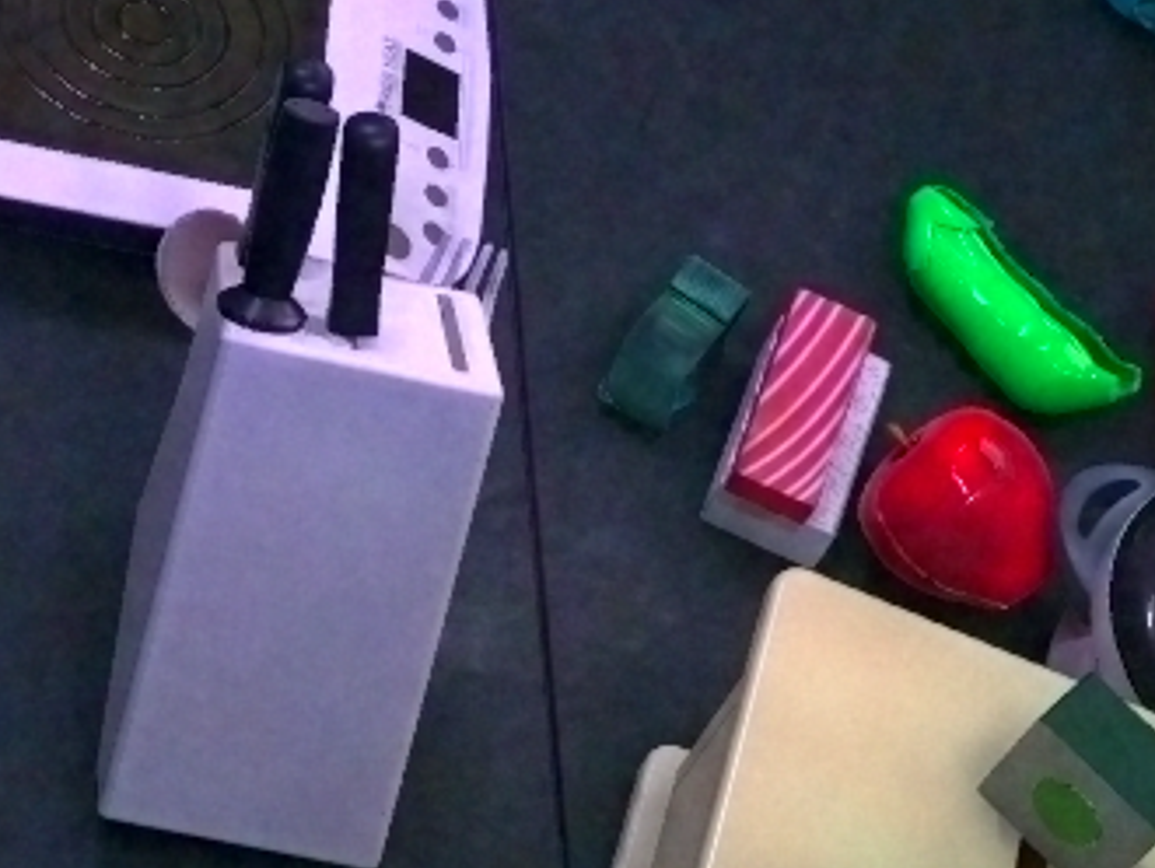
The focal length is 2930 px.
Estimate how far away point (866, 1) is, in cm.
101.2
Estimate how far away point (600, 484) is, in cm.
86.7
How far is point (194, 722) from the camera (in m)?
0.738
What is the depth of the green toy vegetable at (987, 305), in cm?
90.6
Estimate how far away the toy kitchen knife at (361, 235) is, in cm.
72.6
